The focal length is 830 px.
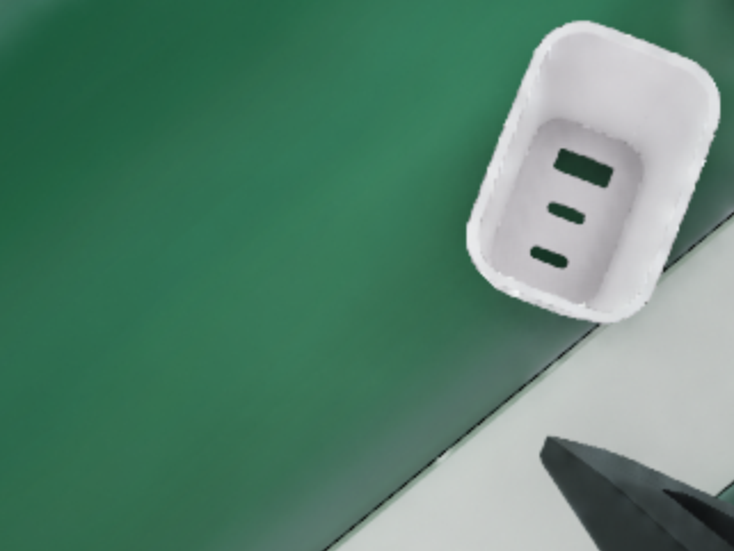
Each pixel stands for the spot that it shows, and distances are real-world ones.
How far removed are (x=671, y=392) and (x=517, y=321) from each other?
3.5 centimetres

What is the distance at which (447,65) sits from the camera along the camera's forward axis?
0.180 meters

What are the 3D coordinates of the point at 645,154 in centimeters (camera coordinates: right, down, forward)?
(5.8, -2.5, 16.7)

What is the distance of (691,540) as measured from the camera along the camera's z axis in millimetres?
68

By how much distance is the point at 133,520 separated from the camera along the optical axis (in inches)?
7.34

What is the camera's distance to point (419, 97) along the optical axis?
18.1 centimetres

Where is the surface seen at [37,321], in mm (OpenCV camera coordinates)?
(-69, 10, 192)

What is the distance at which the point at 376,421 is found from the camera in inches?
7.05

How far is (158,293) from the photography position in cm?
18.8

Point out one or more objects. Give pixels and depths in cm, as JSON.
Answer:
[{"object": "white housing", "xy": [611, 72], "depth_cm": 13.5}]

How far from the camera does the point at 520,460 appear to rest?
16.8 cm

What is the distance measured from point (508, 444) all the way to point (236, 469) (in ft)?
0.192

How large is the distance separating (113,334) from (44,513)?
40 millimetres

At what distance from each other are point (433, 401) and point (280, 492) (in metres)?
0.038

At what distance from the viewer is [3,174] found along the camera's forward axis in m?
0.194
